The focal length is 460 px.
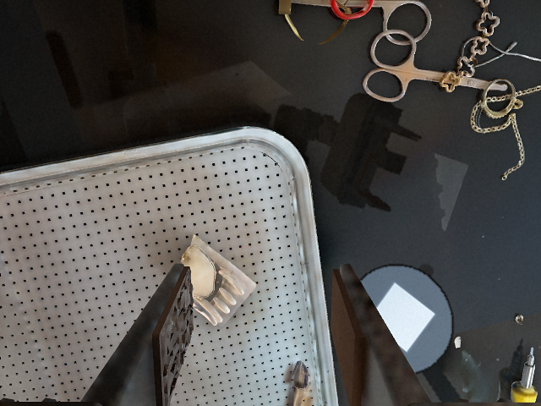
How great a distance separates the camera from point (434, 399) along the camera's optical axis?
36.4cm

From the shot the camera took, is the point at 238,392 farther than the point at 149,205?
Yes

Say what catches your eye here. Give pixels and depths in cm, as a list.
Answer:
- white perforated tray (106,163): 26.1 cm
- beige accessory (201,270): 28.2 cm
- small steel scissors (406,74): 27.6 cm
- long gold chain (494,99): 28.6 cm
- clover link bracelet (475,42): 27.6 cm

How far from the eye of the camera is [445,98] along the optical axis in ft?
0.944

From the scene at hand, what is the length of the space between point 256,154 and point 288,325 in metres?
0.122

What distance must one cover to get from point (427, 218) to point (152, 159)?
0.183 metres

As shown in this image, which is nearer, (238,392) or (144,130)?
(144,130)

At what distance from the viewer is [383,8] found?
0.861 ft

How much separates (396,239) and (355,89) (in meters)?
0.106

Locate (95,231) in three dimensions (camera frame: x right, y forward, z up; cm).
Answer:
(-10.5, 27.6, -1.7)

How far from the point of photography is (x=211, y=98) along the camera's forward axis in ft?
0.871

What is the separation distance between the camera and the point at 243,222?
0.290 metres

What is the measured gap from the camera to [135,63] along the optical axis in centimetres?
25.3

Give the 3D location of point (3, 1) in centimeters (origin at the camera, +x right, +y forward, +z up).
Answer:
(-13.5, 23.4, 10.2)

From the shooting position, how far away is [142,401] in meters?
0.111

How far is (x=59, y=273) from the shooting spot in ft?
0.921

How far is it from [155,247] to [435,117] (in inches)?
7.59

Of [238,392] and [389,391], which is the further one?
[238,392]
